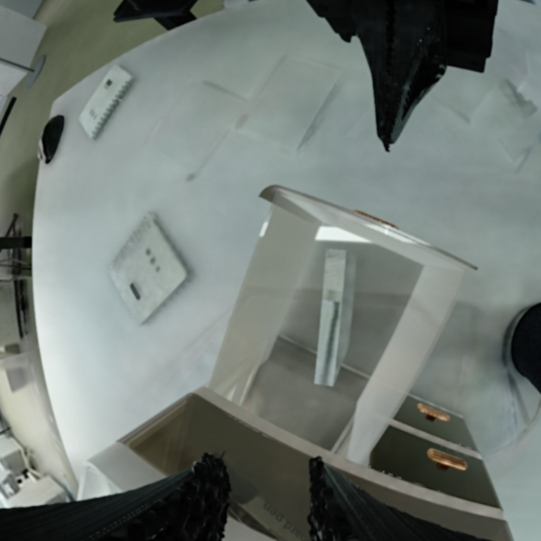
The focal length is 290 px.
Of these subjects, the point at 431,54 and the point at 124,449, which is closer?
the point at 124,449

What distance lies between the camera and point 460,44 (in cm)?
11.0

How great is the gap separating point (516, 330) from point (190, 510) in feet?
0.948

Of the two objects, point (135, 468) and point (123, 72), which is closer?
point (135, 468)

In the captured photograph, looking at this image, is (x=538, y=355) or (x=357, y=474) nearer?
(x=357, y=474)

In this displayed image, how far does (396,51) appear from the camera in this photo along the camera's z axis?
10.2cm

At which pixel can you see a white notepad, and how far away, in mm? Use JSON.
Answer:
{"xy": [145, 252], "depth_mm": 328}

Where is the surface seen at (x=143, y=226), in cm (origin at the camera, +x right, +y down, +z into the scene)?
(-15.2, -5.4, 32.8)

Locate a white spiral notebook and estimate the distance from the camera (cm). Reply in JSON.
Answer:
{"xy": [91, 112], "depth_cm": 37.0}

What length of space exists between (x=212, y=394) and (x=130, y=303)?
0.238 meters

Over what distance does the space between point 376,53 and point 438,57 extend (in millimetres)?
47

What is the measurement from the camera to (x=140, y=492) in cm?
3.5

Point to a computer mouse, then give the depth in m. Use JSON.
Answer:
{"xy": [55, 128], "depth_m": 0.401}

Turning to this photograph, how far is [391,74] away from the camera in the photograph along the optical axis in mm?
108

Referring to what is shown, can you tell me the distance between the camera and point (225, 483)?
0.209ft

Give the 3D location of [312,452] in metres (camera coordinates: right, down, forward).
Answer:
(0.021, 0.094, 0.130)

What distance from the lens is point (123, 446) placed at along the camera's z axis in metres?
0.094

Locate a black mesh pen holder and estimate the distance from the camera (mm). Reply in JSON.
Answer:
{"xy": [529, 355], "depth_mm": 166}

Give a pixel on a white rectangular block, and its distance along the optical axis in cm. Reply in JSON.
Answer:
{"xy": [332, 360], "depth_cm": 15.8}

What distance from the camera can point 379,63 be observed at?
109 millimetres

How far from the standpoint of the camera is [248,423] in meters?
0.140

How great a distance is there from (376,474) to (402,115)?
7.53 inches
